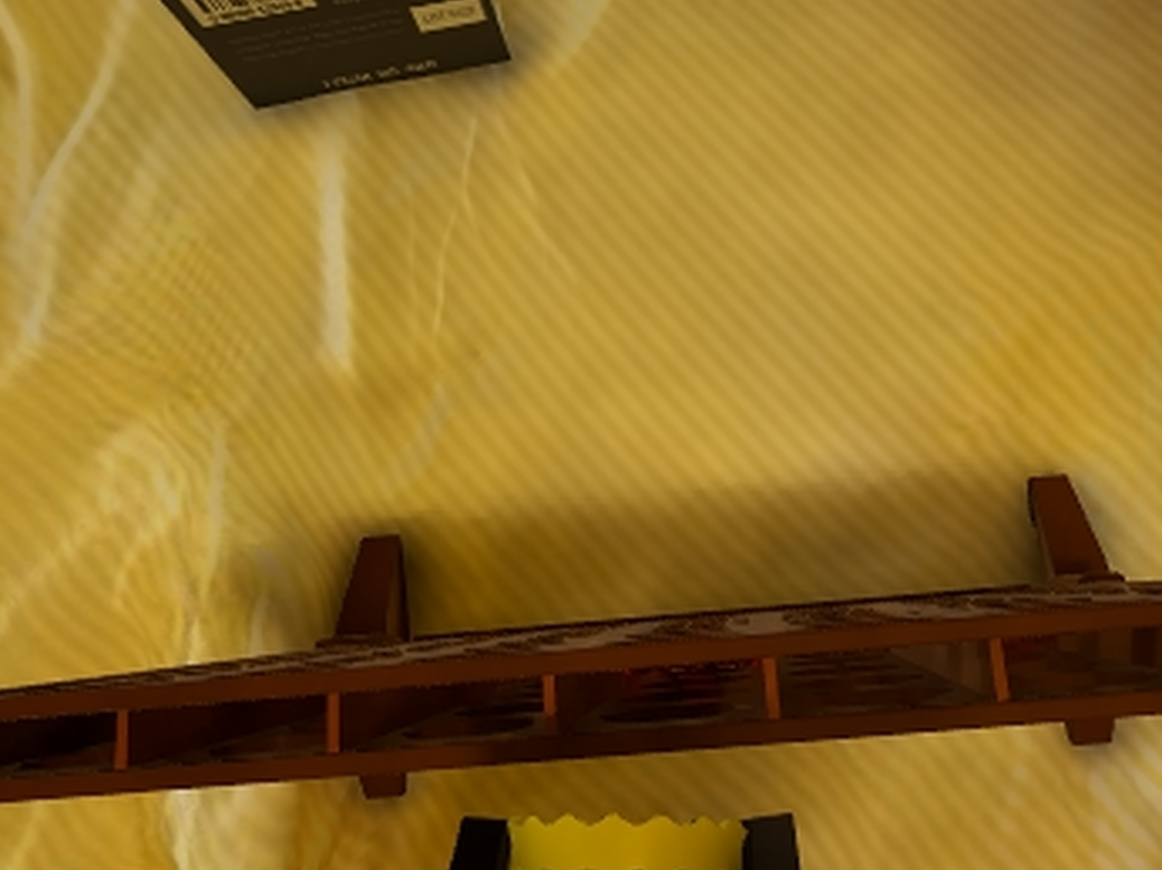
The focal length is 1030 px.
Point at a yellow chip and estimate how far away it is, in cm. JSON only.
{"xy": [626, 854], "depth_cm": 11.5}
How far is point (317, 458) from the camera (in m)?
0.407
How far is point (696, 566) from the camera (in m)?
0.394
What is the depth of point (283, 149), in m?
0.431
